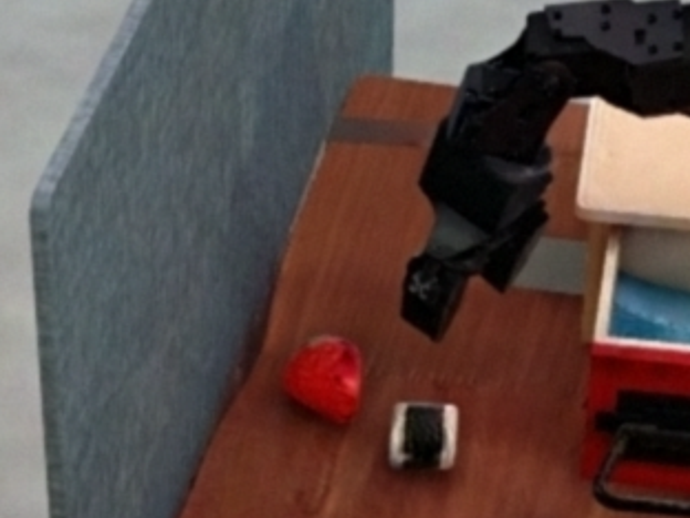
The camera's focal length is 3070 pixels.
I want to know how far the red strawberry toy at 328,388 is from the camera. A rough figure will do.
About 1.7 metres
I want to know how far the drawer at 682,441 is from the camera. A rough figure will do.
About 1.6 metres
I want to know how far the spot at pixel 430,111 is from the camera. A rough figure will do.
About 1.9 metres
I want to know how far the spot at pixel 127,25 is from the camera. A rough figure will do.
About 1.4 metres
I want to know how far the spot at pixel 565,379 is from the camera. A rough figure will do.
About 1.7 metres
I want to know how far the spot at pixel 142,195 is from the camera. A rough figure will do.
About 1.5 metres
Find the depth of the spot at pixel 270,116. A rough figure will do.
About 1.7 metres
